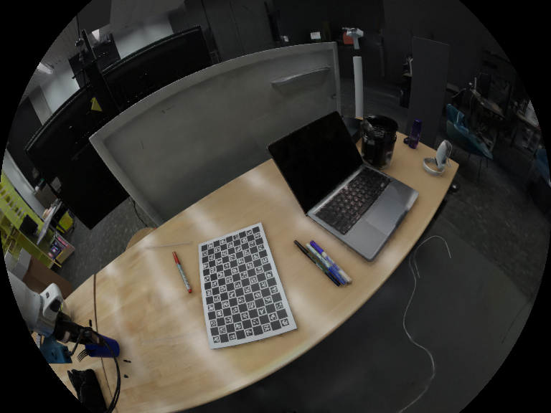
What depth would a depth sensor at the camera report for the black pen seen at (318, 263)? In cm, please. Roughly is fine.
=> 42 centimeters
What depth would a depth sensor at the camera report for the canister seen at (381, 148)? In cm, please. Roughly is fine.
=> 53 centimeters
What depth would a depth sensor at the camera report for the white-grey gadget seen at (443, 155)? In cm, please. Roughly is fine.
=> 48 centimeters
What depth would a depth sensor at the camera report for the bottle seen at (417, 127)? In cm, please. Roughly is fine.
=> 57 centimeters
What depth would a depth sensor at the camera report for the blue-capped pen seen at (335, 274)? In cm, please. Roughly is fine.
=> 39 centimeters
